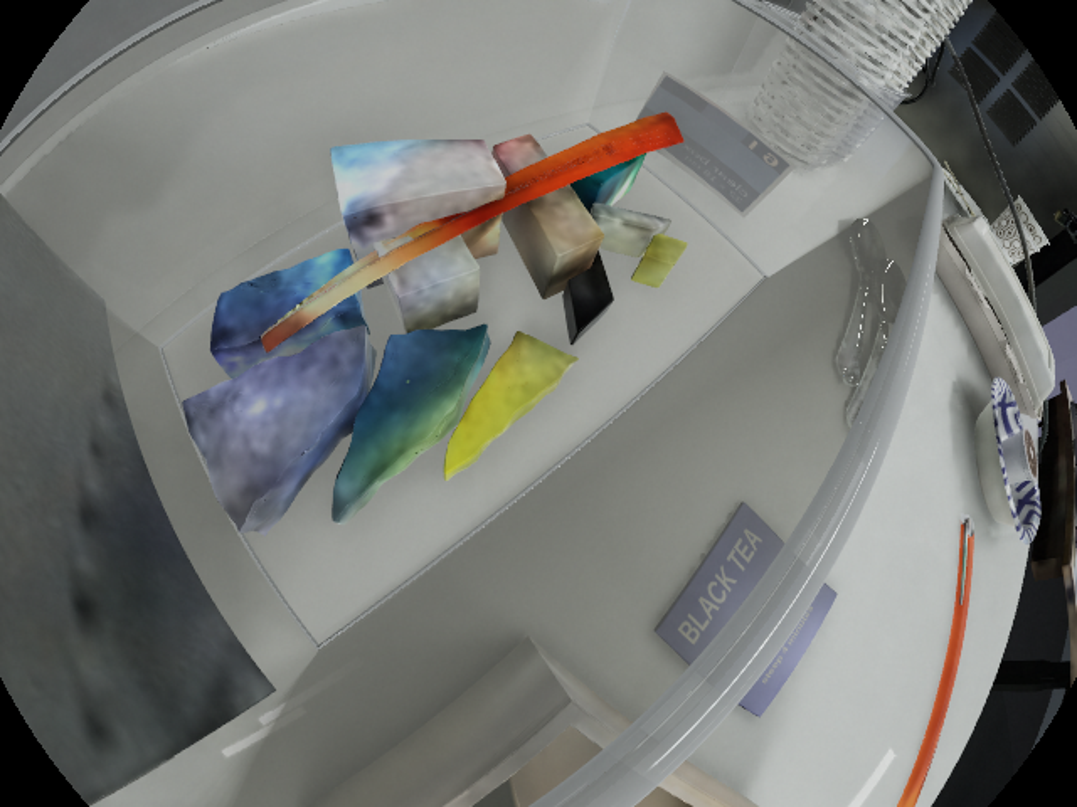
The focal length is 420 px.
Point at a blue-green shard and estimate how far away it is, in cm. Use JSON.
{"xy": [443, 365], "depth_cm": 13.8}
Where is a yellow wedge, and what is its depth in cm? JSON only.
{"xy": [512, 379], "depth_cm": 14.7}
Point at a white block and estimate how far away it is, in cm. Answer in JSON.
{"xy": [406, 192], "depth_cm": 12.6}
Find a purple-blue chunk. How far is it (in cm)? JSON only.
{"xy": [261, 414], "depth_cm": 11.6}
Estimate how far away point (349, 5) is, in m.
0.092
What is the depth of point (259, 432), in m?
0.113
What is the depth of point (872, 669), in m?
0.139
